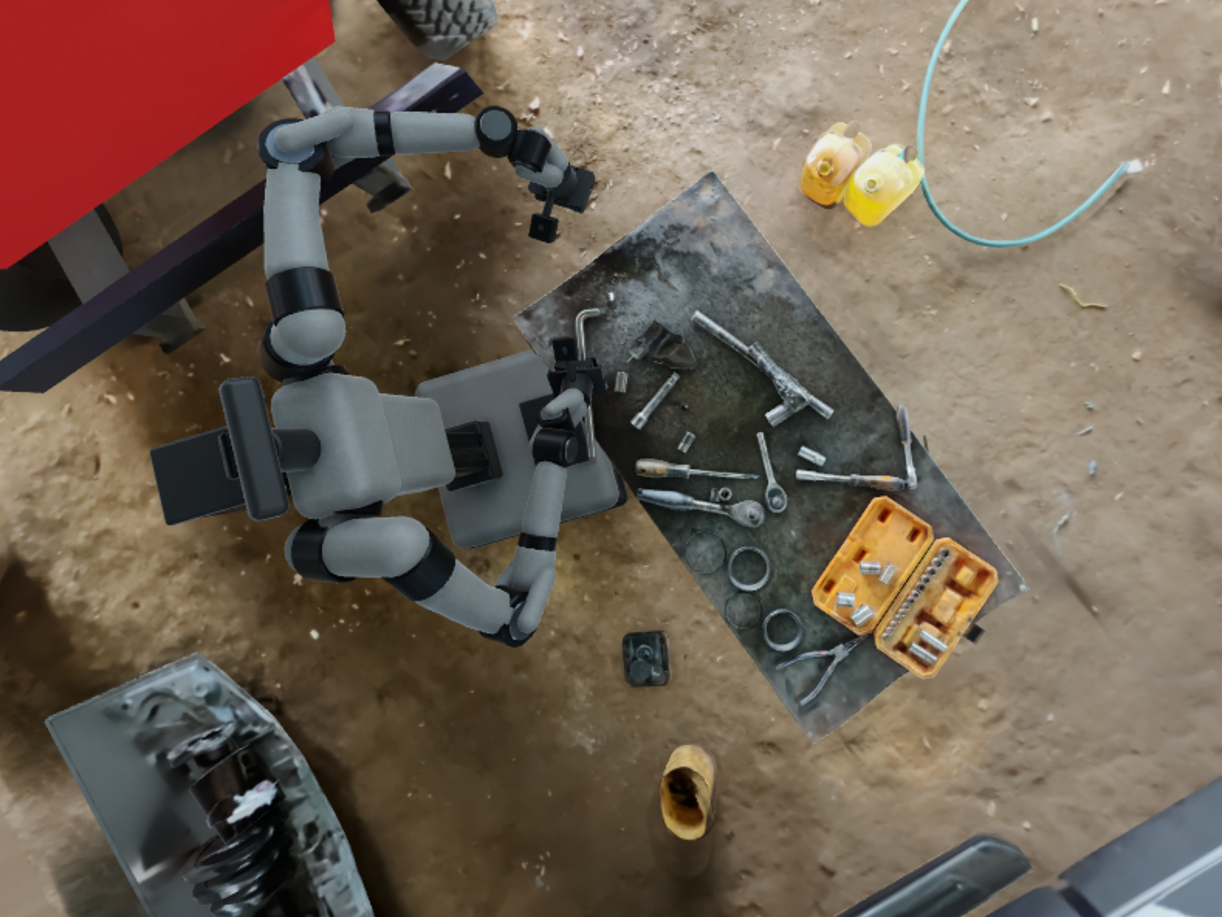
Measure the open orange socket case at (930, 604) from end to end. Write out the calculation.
Physical span ≈ 30.2 cm
Edge pixels: (841, 545), (980, 638)
Span in the image = √((980 - 841)² + (638 - 545)²) = 167 px
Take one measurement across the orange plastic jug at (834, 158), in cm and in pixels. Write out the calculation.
Physical span ≈ 24.9 cm
Edge pixels: (810, 199), (858, 122)
Span in the image = √((858 - 810)² + (199 - 122)²) = 91 px
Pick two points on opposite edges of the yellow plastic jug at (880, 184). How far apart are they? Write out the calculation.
Physical span ≈ 24.9 cm
Edge pixels: (850, 212), (918, 150)
Span in the image = √((918 - 850)² + (212 - 150)²) = 92 px
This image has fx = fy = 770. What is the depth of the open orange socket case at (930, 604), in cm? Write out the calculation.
Distance = focal length · physical span / span in the image = 770 · 30.2 / 167 = 139.2 cm
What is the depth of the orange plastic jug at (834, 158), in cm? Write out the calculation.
Distance = focal length · physical span / span in the image = 770 · 24.9 / 91 = 210.7 cm
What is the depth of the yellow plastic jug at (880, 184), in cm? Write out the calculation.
Distance = focal length · physical span / span in the image = 770 · 24.9 / 92 = 208.4 cm
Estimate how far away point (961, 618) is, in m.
1.414
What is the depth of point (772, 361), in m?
1.447
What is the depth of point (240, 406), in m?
0.943
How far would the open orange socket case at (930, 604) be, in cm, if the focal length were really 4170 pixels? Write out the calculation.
Distance = focal length · physical span / span in the image = 4170 · 30.2 / 167 = 754.1 cm
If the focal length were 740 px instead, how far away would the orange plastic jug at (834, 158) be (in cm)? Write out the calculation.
Distance = focal length · physical span / span in the image = 740 · 24.9 / 91 = 202.5 cm
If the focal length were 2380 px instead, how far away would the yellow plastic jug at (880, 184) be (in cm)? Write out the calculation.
Distance = focal length · physical span / span in the image = 2380 · 24.9 / 92 = 644.2 cm
